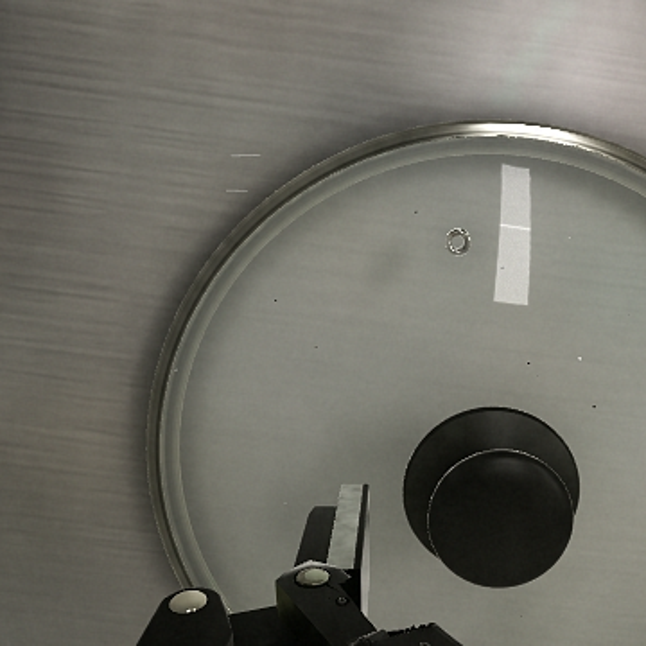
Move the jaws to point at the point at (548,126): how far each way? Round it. right by 2 centimeters, up by 10 centimeters
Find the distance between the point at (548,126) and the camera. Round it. 23 centimeters
